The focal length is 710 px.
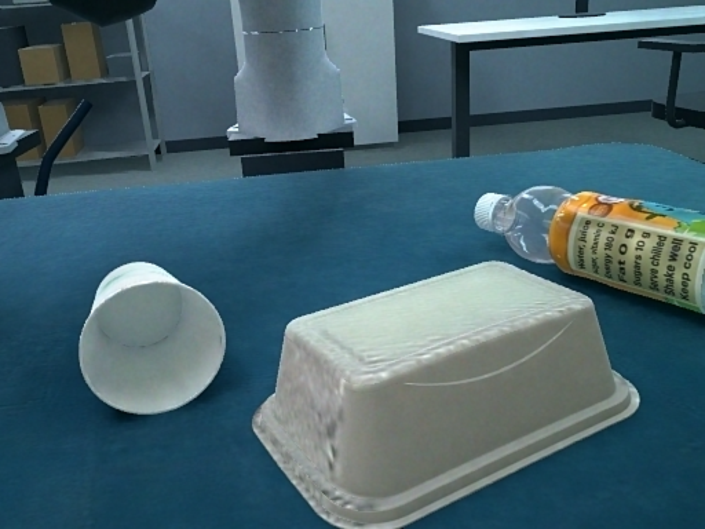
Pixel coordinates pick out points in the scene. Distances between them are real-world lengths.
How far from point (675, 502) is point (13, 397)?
342 mm

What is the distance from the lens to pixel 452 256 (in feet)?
1.835

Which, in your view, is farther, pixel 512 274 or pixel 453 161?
pixel 453 161

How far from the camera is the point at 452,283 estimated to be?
37.8 centimetres

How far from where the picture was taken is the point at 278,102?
0.947 m

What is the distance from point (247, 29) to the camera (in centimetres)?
93.9

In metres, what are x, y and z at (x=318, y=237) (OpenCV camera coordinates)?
(-0.030, -0.024, 0.623)

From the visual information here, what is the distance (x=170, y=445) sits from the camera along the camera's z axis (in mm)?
347

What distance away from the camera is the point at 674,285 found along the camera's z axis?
0.425 m

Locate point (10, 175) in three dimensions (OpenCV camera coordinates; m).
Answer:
(-0.514, -0.133, 1.063)

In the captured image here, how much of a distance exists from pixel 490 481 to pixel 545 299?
0.311ft

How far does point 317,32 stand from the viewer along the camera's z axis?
946 mm

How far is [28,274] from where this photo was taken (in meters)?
0.582

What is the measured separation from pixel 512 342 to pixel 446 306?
4.1cm

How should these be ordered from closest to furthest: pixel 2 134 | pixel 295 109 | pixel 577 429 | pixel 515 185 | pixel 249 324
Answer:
pixel 577 429 → pixel 249 324 → pixel 515 185 → pixel 295 109 → pixel 2 134

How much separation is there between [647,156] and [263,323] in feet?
1.819

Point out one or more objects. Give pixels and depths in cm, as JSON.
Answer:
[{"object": "white paper cup", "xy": [131, 367], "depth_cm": 41.6}, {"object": "orange juice bottle", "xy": [545, 225], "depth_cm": 49.3}, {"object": "beige food container", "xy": [450, 386], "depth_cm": 30.3}]

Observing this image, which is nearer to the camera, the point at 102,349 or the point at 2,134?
the point at 102,349
